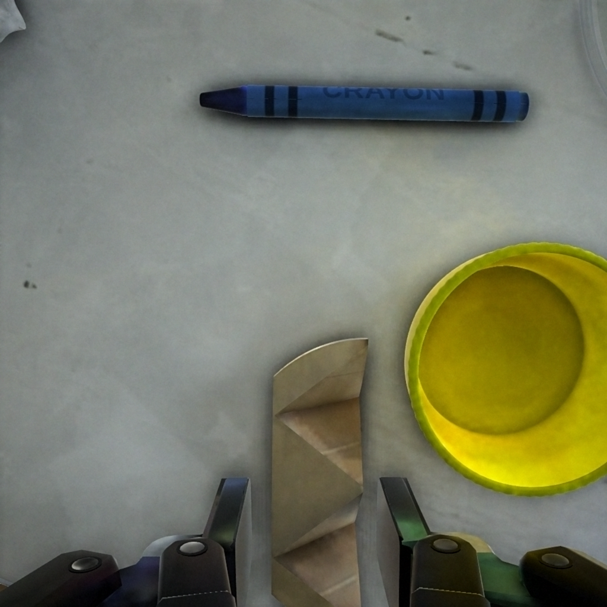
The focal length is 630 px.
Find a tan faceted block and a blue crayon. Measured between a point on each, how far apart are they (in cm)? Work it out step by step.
Tan faceted block: at (320, 414), depth ≈ 16.2 cm
Blue crayon: at (354, 98), depth ≈ 16.2 cm
Gap in the image plane ≈ 8.1 cm
Depth gap = 16.2 - 16.2 = 0.0 cm
Total distance = √(gap in the image plane² + depth gap²) = √(8.1² + 0.0²) = 8.1 cm
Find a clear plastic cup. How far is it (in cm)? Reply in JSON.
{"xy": [588, 32], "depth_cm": 16.5}
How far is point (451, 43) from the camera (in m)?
0.17
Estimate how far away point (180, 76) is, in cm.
17.0
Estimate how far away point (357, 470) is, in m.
0.16
